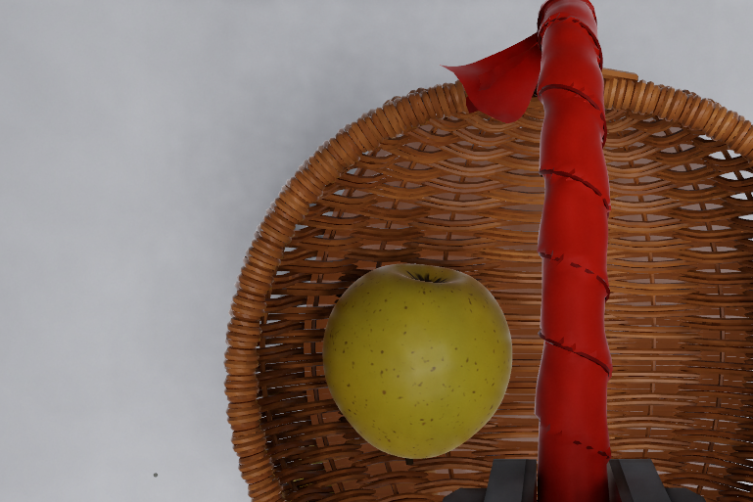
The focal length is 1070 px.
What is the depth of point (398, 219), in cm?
34.5
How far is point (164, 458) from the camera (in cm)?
41.5
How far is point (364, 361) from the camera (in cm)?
30.9
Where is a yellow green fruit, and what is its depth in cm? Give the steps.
Pixel: (432, 361)
Edge pixels: (364, 275), (472, 436)
Apparent size = √((472 − 364)² + (436 − 275)²) = 194 px
Physical size ≈ 5.9 cm
Distance from the camera = focal length × physical size / apparent size = 1070 × 5.9 / 194 = 32.5 cm
